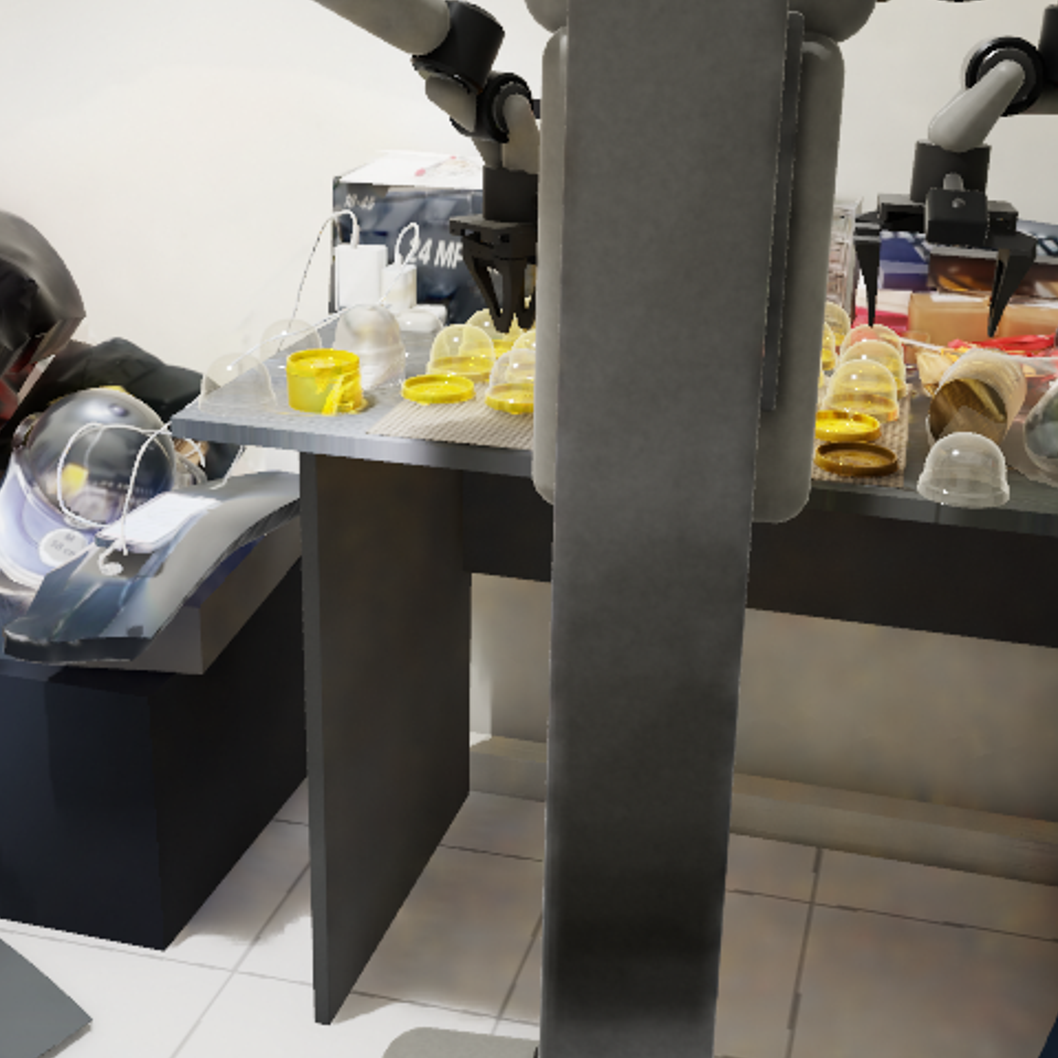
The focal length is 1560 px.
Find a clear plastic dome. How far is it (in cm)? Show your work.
Pixel: (245, 395)
Opposite edges: (202, 384), (271, 384)
Apparent span = 271 - 202 = 69 px
Physical span ≈ 5.9 cm
Distance from the camera = focal length · physical span / apparent span = 1560 · 5.9 / 69 = 133.4 cm
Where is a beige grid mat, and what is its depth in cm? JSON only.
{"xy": [408, 415], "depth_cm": 138.6}
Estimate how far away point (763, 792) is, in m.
2.007
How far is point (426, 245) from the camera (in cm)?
168.4
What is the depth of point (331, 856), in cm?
160.1
